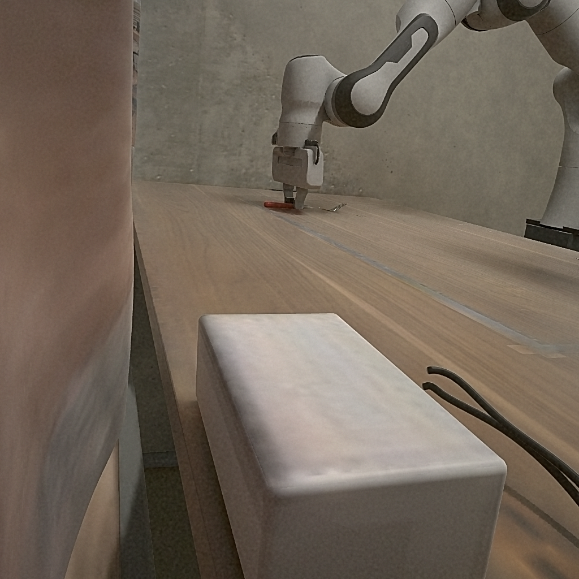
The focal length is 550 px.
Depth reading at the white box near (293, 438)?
approximately 158 mm
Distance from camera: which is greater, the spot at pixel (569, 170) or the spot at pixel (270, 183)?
the spot at pixel (270, 183)
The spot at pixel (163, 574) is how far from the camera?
approximately 1291 mm
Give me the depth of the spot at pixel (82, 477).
approximately 232 mm
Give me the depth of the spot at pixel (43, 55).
approximately 151 mm
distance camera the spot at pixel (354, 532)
approximately 145 mm
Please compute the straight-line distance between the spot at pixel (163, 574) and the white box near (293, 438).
approximately 1329 mm
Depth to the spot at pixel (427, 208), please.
approximately 1769 mm
